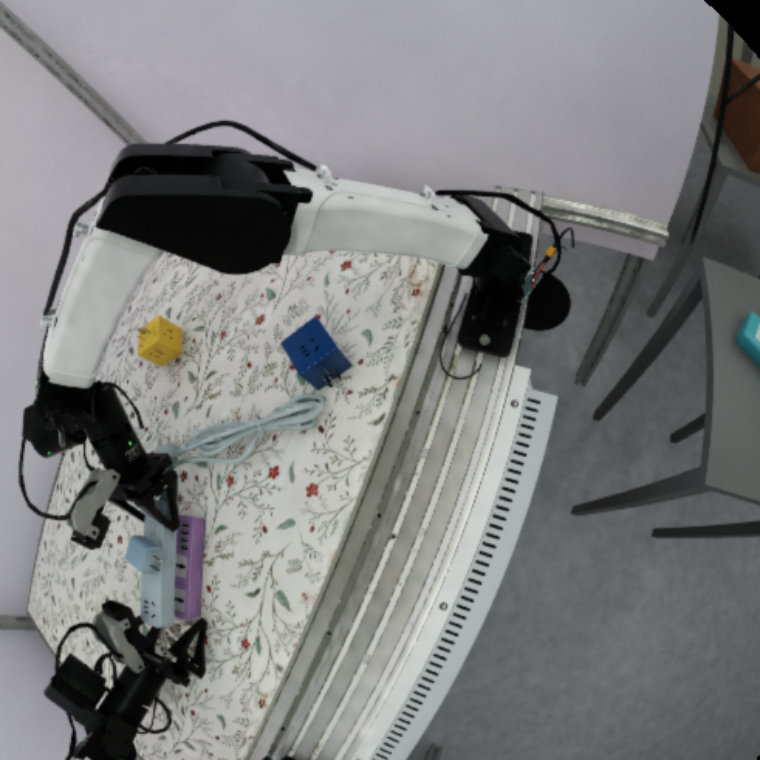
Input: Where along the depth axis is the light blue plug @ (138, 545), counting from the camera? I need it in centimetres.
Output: Close to 40.6cm.
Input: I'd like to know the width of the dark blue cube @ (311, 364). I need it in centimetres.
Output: 6.2cm wide.
